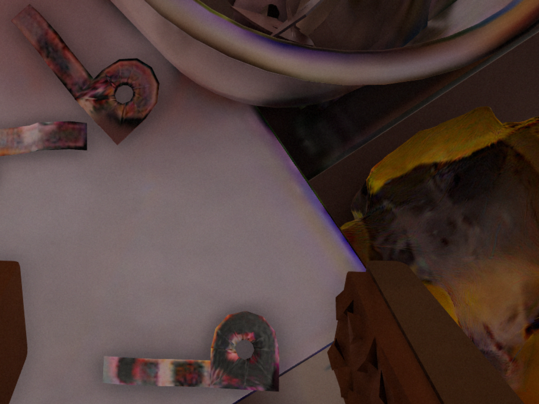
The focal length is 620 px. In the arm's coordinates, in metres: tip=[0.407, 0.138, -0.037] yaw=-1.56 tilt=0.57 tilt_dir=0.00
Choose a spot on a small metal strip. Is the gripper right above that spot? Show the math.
Small metal strip: at (108, 106)
Going straight down, the gripper lands at: (175, 310)
Offset right in the image ~ -0.012 m
Offset up in the image ~ 0.031 m
Image right, in the arm's axes = (cos(yaw), sin(yaw)) = (cos(-1.56), sin(-1.56)) = (0.011, -1.000)
Image up, in the arm's axes = (-sin(yaw), cos(yaw)) = (1.000, 0.011)
Move = offset right * image right + offset up * image up = -0.012 * (0.011, -1.000) + 0.031 * (1.000, 0.011) = (0.031, 0.012) m
Target = tip + move = (0.407, 0.138) + (0.031, 0.012) = (0.438, 0.150) m
Length of the move = sqrt(0.031**2 + 0.012**2) = 0.033 m
Lined up (within 0.02 m)? 0.033 >= 0.02, so no
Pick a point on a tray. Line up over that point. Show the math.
Tray: at (213, 66)
Going straight down, the gripper lands at: (175, 310)
Offset right in the image ~ 0.003 m
Offset up in the image ~ 0.029 m
Image right, in the arm's axes = (cos(yaw), sin(yaw)) = (cos(-1.56), sin(-1.56)) = (0.011, -1.000)
Image up, in the arm's axes = (-sin(yaw), cos(yaw)) = (1.000, 0.011)
Move = offset right * image right + offset up * image up = 0.003 * (0.011, -1.000) + 0.029 * (1.000, 0.011) = (0.029, -0.003) m
Target = tip + move = (0.407, 0.138) + (0.029, -0.003) = (0.436, 0.135) m
Length of the move = sqrt(0.029**2 + (-0.003)**2) = 0.029 m
Already lined up (within 0.02 m)? 0.029 >= 0.02, so no
